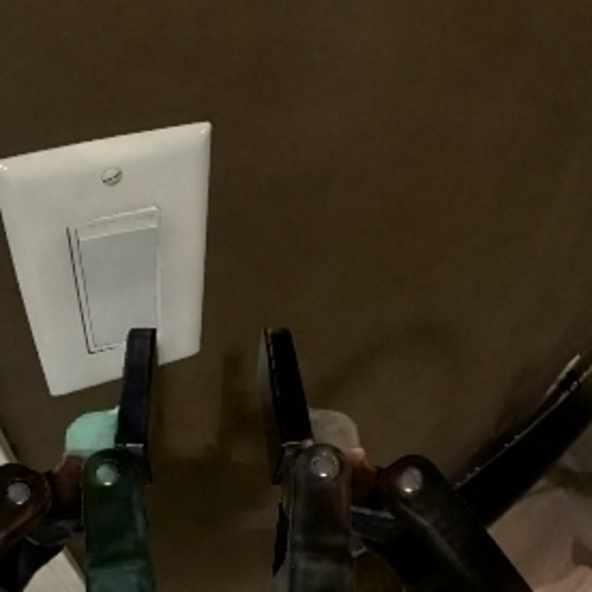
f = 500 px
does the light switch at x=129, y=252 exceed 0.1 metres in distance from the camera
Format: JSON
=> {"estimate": true}
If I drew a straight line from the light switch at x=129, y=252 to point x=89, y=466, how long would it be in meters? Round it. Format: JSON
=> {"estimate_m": 0.09}
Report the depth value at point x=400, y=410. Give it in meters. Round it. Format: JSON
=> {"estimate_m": 0.50}
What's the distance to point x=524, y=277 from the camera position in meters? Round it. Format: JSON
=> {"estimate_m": 0.47}
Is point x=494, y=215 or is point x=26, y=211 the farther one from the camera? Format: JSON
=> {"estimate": "point x=494, y=215"}
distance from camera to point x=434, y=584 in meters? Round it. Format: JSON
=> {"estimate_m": 0.09}
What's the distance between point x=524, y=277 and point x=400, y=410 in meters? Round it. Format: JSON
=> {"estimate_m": 0.18}
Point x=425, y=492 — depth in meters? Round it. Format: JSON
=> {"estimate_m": 0.10}
